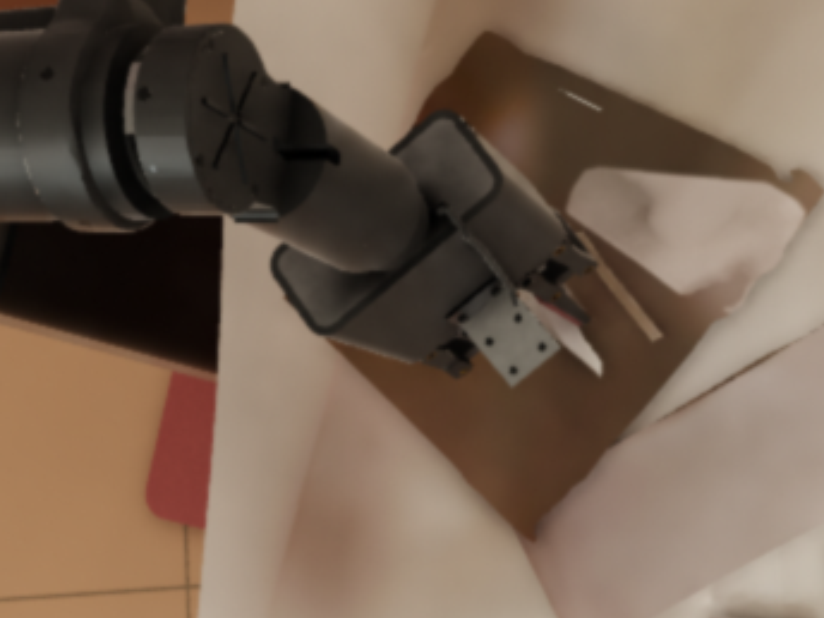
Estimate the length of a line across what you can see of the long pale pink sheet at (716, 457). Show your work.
Real span ≈ 8.6 cm
Edge pixels: (686, 402), (768, 551)
Apparent span = √((768 − 686)² + (551 − 402)²) = 170 px
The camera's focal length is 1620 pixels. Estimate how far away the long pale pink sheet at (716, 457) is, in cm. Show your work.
Depth = focal length × real span ÷ apparent span = 1620 × 8.6 ÷ 170 = 82.0 cm
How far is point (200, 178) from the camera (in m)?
0.473
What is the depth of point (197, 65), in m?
0.469
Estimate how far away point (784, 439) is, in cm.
81.4
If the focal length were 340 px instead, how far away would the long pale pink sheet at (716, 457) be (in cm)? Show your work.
Depth = focal length × real span ÷ apparent span = 340 × 8.6 ÷ 170 = 17.2 cm
